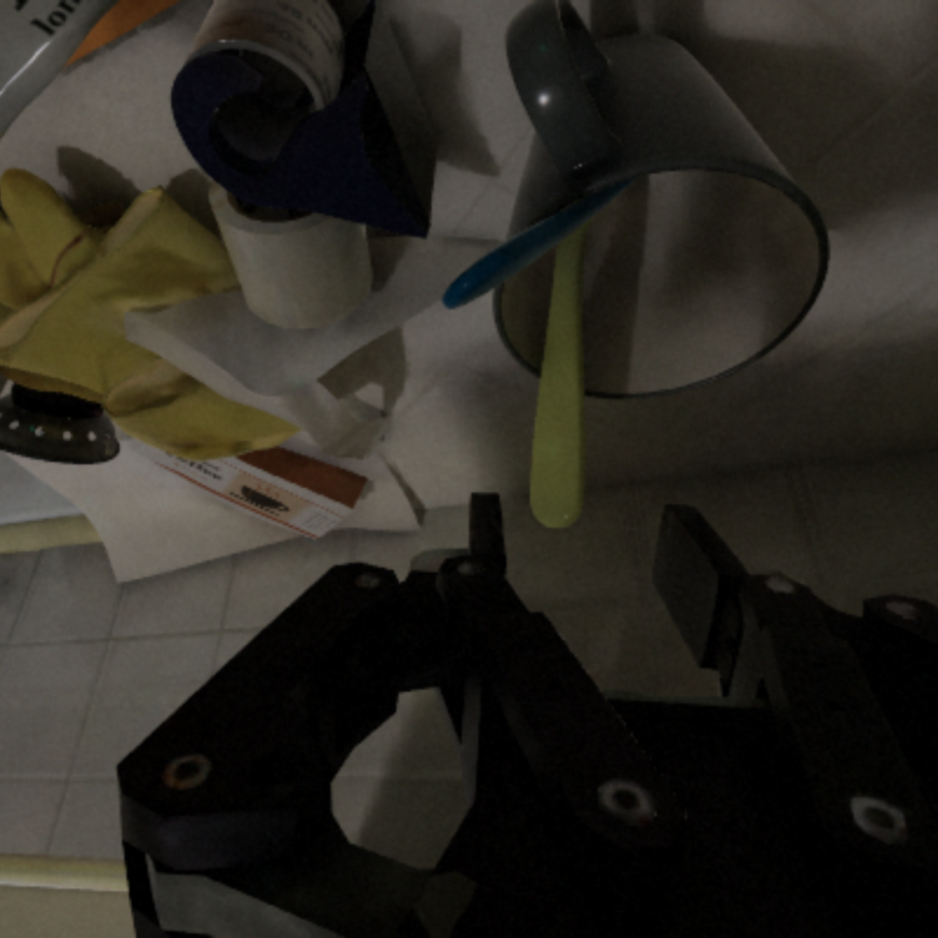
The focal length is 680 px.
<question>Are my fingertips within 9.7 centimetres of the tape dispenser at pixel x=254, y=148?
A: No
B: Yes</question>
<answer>A</answer>
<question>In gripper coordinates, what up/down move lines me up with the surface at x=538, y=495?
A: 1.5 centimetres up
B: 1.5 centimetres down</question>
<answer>B</answer>
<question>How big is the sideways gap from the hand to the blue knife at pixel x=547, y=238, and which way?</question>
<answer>0.8 centimetres to the left.</answer>
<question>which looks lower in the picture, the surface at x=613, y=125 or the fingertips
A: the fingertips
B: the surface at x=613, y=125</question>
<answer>A</answer>
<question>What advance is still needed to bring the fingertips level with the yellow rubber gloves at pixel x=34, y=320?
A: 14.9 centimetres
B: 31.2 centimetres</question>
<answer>A</answer>
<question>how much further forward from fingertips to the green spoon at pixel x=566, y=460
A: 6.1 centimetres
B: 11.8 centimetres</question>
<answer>A</answer>
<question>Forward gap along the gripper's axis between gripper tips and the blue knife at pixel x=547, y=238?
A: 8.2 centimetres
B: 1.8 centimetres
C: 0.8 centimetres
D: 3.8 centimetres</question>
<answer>B</answer>
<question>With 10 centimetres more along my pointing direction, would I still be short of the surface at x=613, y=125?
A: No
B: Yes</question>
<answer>A</answer>
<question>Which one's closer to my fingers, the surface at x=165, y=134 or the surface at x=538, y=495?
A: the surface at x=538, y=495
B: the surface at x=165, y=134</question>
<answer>A</answer>
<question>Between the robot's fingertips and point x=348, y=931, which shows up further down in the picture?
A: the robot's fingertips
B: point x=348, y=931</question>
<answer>B</answer>
